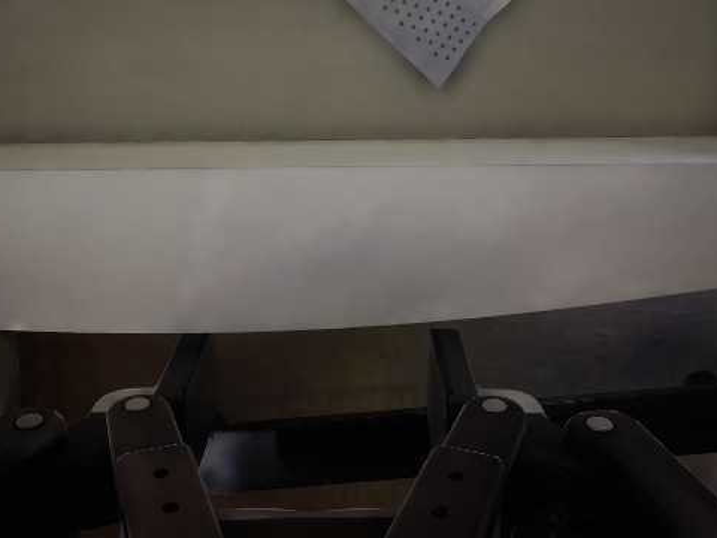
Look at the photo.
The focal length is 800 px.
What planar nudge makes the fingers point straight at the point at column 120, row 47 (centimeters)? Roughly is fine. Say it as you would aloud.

Eight centimetres to the left, seven centimetres up.

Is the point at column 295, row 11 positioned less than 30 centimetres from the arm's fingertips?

Yes.

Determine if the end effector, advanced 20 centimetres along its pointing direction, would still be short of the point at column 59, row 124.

No.

